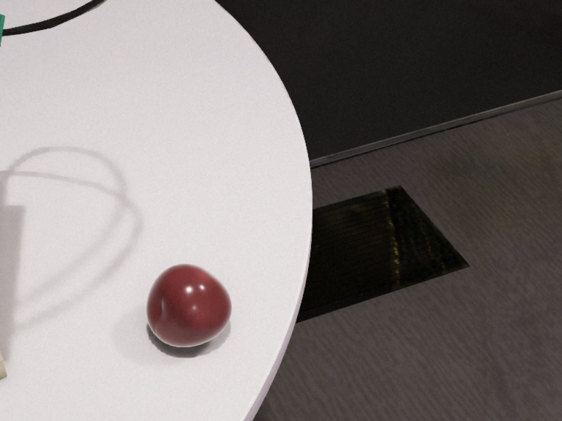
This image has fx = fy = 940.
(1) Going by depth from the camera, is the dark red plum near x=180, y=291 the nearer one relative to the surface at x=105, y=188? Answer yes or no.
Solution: Yes
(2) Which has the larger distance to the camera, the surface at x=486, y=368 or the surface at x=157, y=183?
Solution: surface at x=486, y=368
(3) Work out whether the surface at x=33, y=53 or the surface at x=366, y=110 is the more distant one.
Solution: surface at x=366, y=110
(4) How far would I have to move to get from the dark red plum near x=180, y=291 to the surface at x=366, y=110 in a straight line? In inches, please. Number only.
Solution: 53.9
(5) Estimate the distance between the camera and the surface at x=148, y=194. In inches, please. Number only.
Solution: 28.3
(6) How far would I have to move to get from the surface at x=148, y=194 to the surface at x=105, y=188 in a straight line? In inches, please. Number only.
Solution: 1.3
